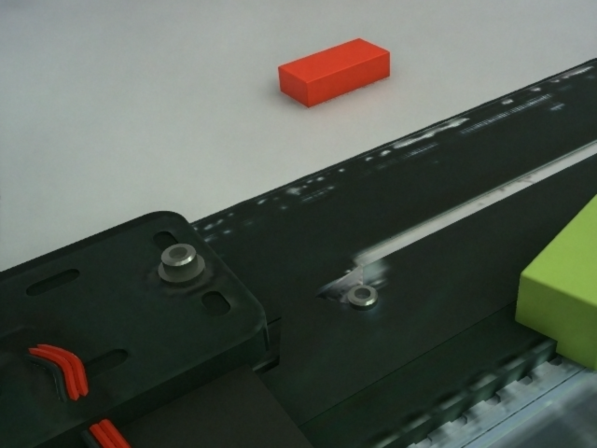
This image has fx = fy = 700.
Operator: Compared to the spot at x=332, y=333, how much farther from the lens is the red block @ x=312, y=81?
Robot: I'd say 4.8 in.
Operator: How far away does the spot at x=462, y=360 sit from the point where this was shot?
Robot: It's 7.5 in away.
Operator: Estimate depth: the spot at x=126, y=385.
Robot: Close to 6.8 in.
